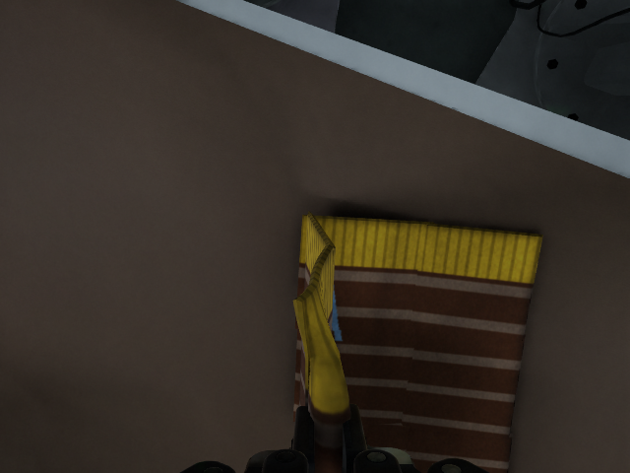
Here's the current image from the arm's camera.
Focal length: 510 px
(1) i need the depth for the point at (570, 205)
Solution: roughly 0.321 m
(2) In terms of distance from the camera, does the point at (189, 428) exceed the point at (416, 189)? Return a boolean.
Solution: true
(3) Guess how far the point at (451, 419) is from the lens.
Solution: roughly 0.369 m
(4) What distance is the point at (595, 325) from the camera at?
Solution: roughly 0.339 m
